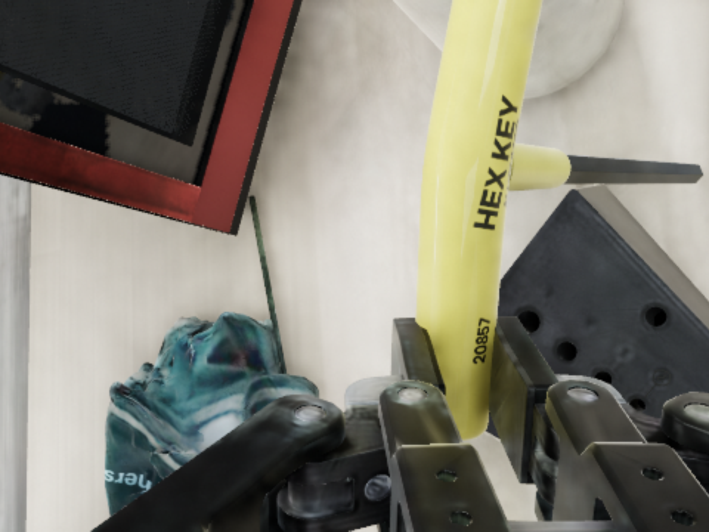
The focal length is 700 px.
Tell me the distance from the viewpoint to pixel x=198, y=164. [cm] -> Pixel x=198, y=164 sits about 41.8cm away.
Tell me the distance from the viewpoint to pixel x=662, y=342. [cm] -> Pixel x=662, y=342 sits about 32.5cm away.
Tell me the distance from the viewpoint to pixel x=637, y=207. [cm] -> Pixel x=637, y=207 sits about 37.1cm away.
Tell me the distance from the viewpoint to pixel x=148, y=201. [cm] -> Pixel x=148, y=201 sits about 38.8cm away.
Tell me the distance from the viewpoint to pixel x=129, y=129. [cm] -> Pixel x=129, y=129 sits about 37.2cm away.
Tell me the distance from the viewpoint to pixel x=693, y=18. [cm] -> Pixel x=693, y=18 sits about 36.9cm away.
